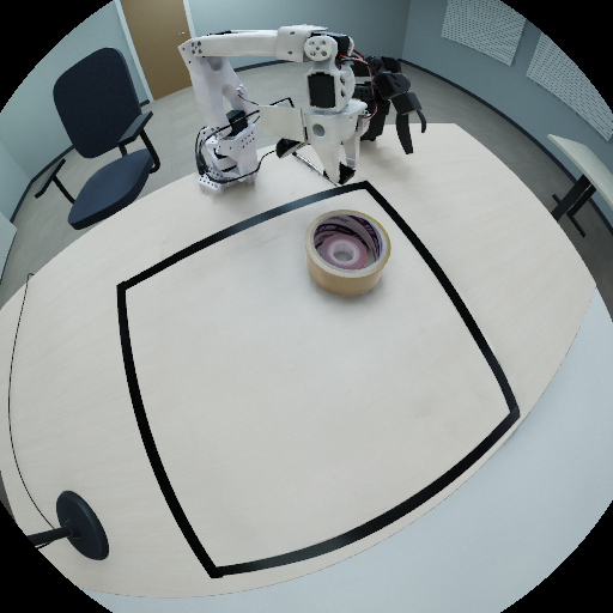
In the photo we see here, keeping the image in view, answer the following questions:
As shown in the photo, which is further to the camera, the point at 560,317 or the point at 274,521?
the point at 560,317

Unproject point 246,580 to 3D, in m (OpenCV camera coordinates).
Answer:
(-0.068, 0.307, 0.151)

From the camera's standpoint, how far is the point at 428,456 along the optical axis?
0.687ft

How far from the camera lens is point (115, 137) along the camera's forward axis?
787 millimetres

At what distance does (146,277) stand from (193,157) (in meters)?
1.854

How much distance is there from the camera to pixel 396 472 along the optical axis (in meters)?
0.206

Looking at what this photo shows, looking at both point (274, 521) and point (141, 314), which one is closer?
point (274, 521)

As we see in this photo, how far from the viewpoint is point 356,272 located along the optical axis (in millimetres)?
245

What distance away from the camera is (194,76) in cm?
17.8

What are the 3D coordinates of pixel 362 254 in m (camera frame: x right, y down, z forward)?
(0.065, -0.061, 0.284)

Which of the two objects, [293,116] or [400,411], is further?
[400,411]

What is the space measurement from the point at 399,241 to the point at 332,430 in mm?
249

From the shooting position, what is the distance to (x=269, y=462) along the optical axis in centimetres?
21.4

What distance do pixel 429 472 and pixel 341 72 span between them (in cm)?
39.4

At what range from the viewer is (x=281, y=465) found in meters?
0.213

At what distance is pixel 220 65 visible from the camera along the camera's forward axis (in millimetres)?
187

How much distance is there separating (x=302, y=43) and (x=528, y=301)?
431mm

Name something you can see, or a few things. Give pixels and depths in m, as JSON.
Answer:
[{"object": "large yellow tape roll", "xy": [328, 273], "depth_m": 0.248}]
